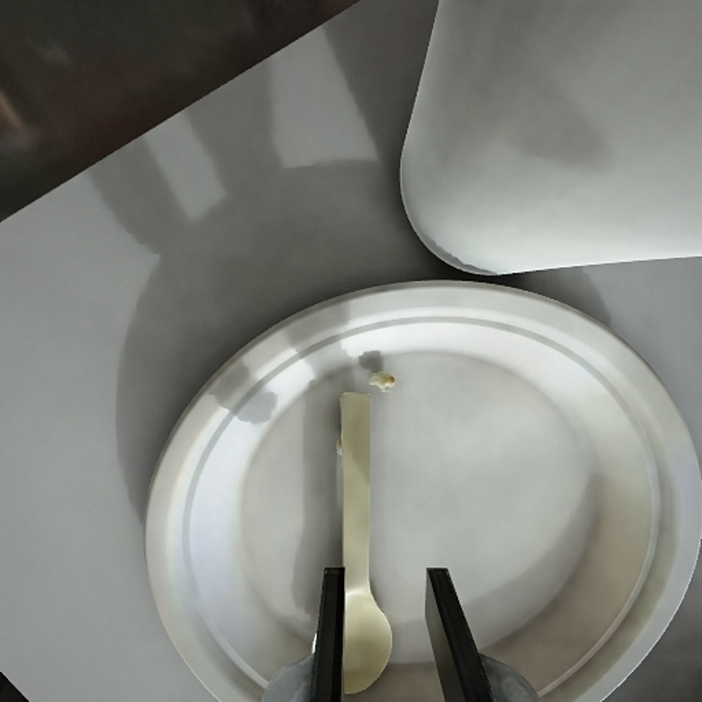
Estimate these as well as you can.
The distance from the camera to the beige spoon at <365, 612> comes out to 0.133 m.
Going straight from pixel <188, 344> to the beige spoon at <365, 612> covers 0.147 m.
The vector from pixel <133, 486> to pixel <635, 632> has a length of 0.229 m.
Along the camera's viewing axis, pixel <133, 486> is 0.127 m out.
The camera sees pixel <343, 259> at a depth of 0.113 m.
